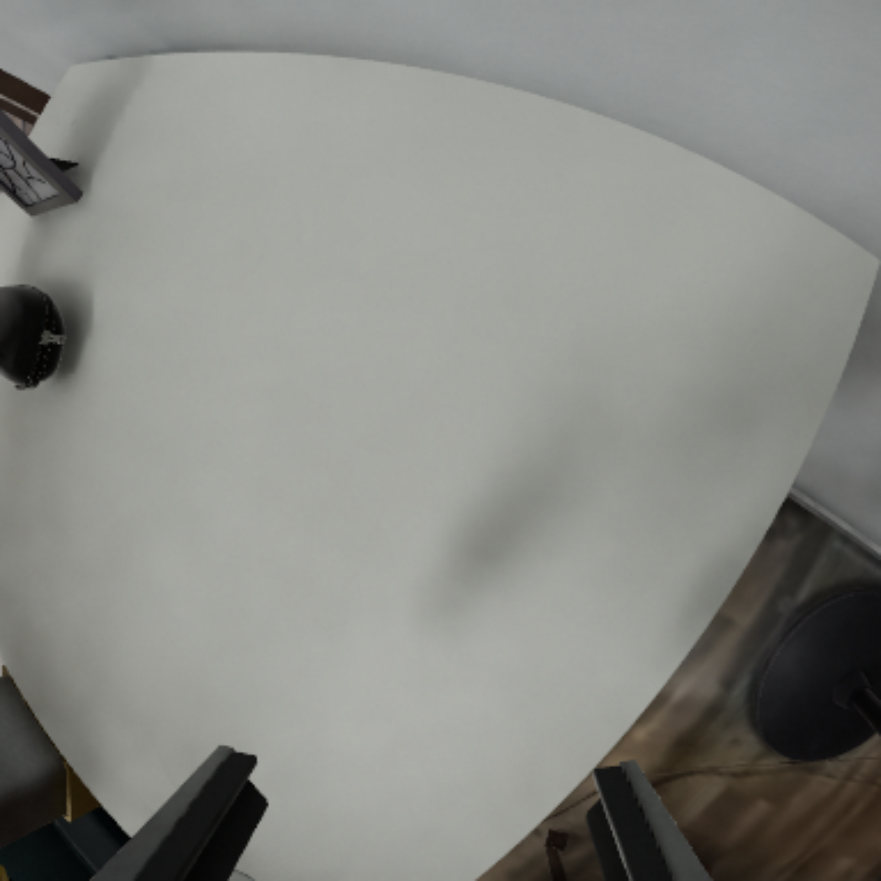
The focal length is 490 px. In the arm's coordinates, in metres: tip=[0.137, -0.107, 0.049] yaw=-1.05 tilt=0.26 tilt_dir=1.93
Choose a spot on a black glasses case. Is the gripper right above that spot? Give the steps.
Black glasses case: at (35, 342)
Where the gripper would land: (476, 680)
Gap right in the picture ≈ -0.287 m
Gap up in the picture ≈ 0.162 m
Picture right, in the arm's axes = (cos(yaw), sin(yaw)) = (cos(-1.05), sin(-1.05)) = (0.498, -0.867)
Picture up, in the arm's axes = (-sin(yaw), cos(yaw)) = (0.867, 0.498)
Move = gap right × picture right + gap up × picture up = -0.287 × (0.498, -0.867) + 0.162 × (0.867, 0.498) = (-0.002, 0.330) m
New position = tip + move = (0.137, -0.107) + (-0.002, 0.330) = (0.135, 0.223) m
Distance to move = √((-0.002)² + 0.330²) = 0.330 m
Lined up (within 0.02 m)? 0.330 ≥ 0.02, so no
